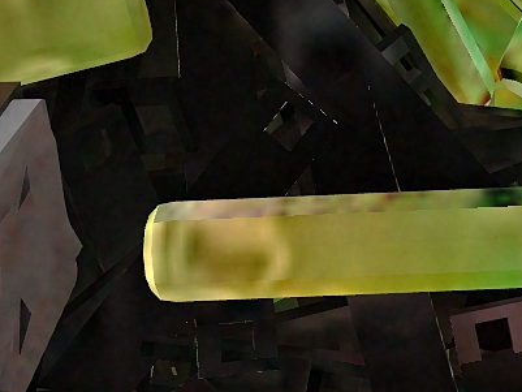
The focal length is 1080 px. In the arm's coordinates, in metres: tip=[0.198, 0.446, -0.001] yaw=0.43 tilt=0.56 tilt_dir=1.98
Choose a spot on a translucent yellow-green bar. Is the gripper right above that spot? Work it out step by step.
Translucent yellow-green bar: pixel (405, 223)
Spot straight below the gripper: (390, 190)
Error right in the picture ≈ 0.001 m
Error up in the picture ≈ -0.003 m
Picture right, in the arm's axes = (cos(yaw), sin(yaw)) = (cos(0.43), sin(0.43)) = (0.909, 0.417)
Picture up, in the arm's axes = (-sin(yaw), cos(yaw)) = (-0.417, 0.909)
Move = error right * picture right + error up * picture up = 0.001 * (0.909, 0.417) + (-0.003) * (-0.417, 0.909) = (0.002, -0.002) m
Target = tip + move = (0.198, 0.446) + (0.002, -0.002) = (0.200, 0.444) m
Length of the move = sqrt(0.002^2 + (-0.002)^2) = 0.003 m
Lined up (within 0.02 m)? 0.003 < 0.02, so yes
